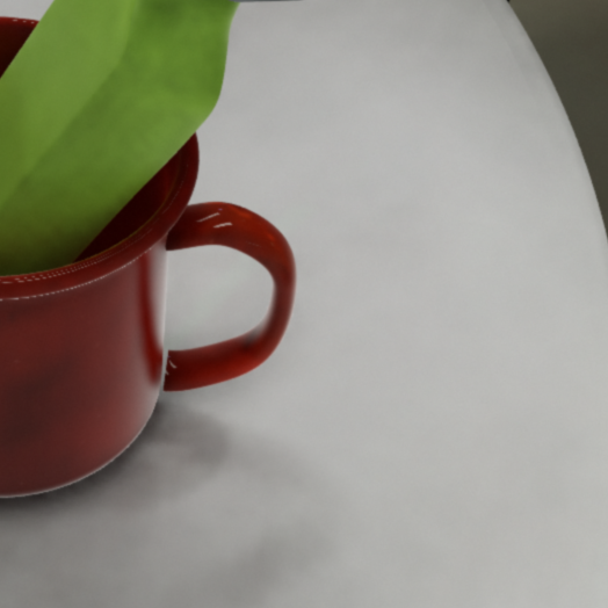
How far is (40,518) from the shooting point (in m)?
0.378

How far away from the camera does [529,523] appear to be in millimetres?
393

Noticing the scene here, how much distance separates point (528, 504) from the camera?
39.7 cm

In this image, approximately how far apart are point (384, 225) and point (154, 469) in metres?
0.115

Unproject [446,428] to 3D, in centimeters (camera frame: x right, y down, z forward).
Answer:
(3.8, 3.3, 41.2)

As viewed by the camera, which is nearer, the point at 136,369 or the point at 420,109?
the point at 136,369

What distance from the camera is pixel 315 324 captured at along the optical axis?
0.433 meters

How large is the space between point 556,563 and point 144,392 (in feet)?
0.362

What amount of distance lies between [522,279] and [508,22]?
0.127 meters

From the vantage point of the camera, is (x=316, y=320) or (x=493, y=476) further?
(x=316, y=320)

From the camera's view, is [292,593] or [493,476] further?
[493,476]

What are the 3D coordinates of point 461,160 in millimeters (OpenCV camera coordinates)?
(49, -45, 490)

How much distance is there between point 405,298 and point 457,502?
0.072m

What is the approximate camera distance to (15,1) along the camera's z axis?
1.709ft

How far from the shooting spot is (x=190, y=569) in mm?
372

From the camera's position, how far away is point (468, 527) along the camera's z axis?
0.390 metres

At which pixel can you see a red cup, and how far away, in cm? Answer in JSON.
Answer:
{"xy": [44, 386], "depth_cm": 34.9}

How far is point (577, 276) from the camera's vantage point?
18.06 inches
